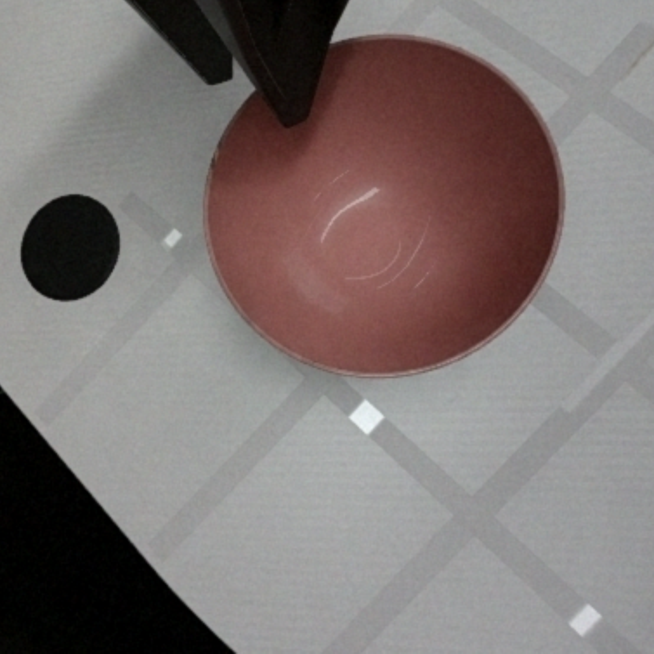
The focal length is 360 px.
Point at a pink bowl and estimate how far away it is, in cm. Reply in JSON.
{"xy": [451, 160], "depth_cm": 15.0}
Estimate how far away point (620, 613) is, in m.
0.15
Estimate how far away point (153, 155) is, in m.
0.20
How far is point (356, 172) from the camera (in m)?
0.17
